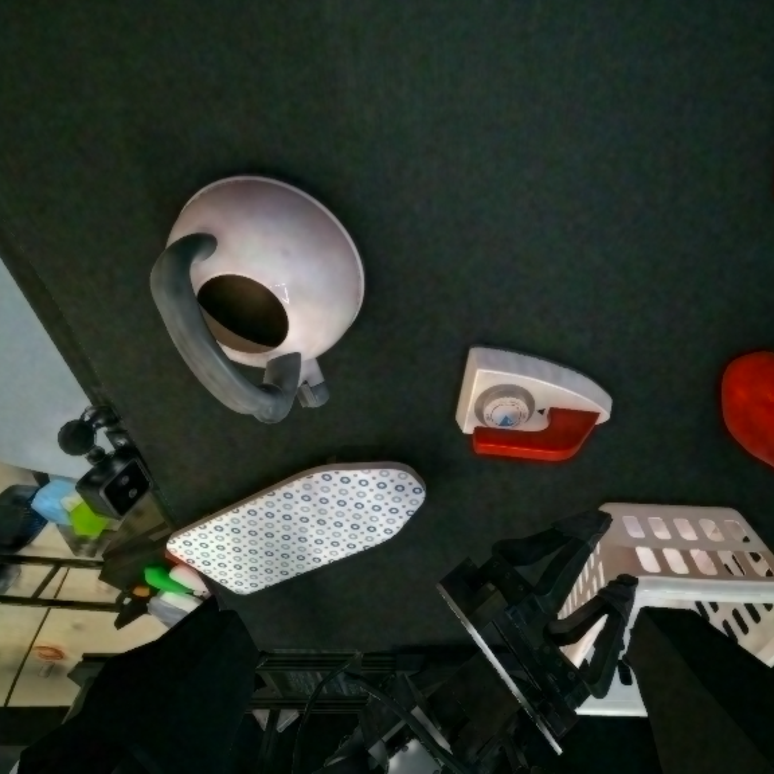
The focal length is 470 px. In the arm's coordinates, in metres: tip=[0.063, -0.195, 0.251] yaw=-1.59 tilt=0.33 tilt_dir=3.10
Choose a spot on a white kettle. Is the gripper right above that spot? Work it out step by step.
White kettle: at (218, 262)
Where the gripper would land: (448, 187)
Error right in the picture ≈ -0.126 m
Error up in the picture ≈ -0.020 m
Picture right, in the arm's axes = (cos(yaw), sin(yaw)) = (cos(-1.59), sin(-1.59)) = (-0.019, -1.000)
Picture up, in the arm's axes = (-sin(yaw), cos(yaw)) = (1.000, -0.019)
Move = error right · picture right + error up · picture up = -0.126 · (-0.019, -1.000) + (-0.020) · (1.000, -0.019) = (-0.018, 0.126) m
Target = tip + move = (0.063, -0.195) + (-0.018, 0.126) = (0.045, -0.069) m
Distance to move = √((-0.018)² + 0.126²) = 0.127 m
Lined up (within 0.02 m)? 0.127 ≥ 0.02, so no
